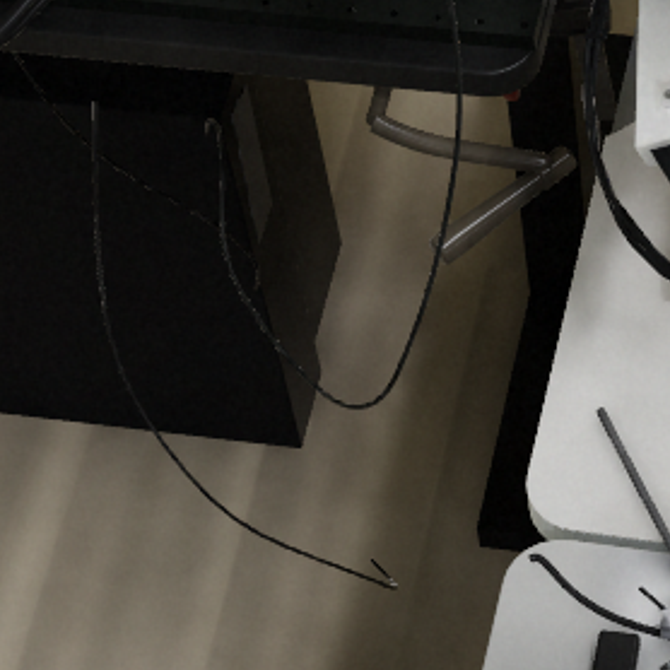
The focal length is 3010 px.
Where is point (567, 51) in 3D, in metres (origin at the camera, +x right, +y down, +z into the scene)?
(0.190, -0.232, 2.459)

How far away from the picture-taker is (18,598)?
2711 mm

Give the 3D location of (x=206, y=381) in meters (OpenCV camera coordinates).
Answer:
(-0.115, 0.042, 2.702)

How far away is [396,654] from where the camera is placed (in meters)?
2.629

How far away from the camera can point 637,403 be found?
1.888 m

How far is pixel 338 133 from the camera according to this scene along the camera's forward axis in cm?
297.0

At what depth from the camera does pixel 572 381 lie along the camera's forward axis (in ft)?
6.244

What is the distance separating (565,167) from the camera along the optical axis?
2054 mm

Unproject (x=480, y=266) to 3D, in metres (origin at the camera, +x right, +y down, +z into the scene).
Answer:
(0.138, -0.065, 2.856)

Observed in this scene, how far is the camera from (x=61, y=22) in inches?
82.50

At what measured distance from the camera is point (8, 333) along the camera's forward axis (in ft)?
8.882

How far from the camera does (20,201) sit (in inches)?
99.68
